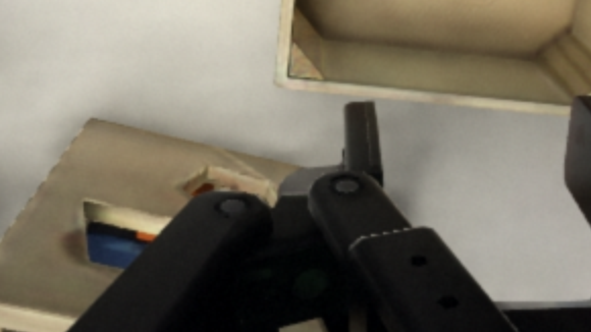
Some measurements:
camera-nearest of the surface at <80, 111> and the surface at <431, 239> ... The surface at <431, 239>
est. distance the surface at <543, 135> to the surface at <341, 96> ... 3.8 inches
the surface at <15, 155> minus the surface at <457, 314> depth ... 10.9 inches
